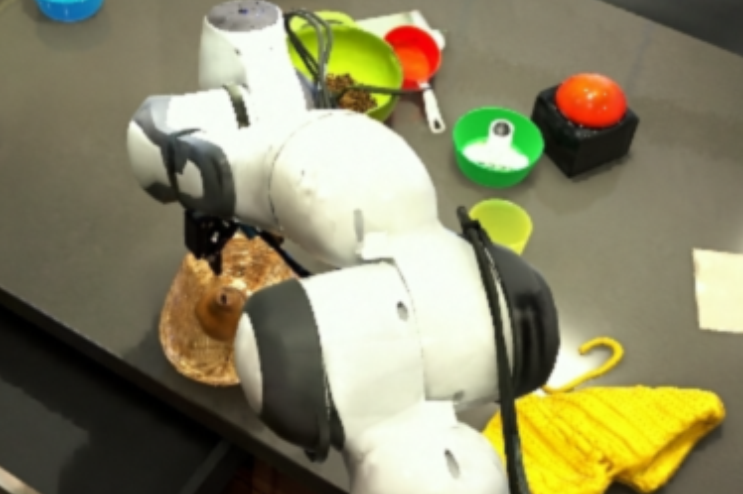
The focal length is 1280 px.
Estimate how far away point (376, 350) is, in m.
0.804
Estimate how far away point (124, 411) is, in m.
1.623
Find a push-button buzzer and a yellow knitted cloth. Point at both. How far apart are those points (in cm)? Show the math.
Push-button buzzer: at (591, 133), depth ≈ 167.7 cm
Yellow knitted cloth: at (634, 443), depth ≈ 140.3 cm
Gap in the image plane ≈ 35.8 cm
Depth gap = 167.7 − 140.3 = 27.4 cm
Total distance = √(gap in the image plane² + depth gap²) = √(35.8² + 27.4²) = 45.1 cm
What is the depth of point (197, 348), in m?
1.524
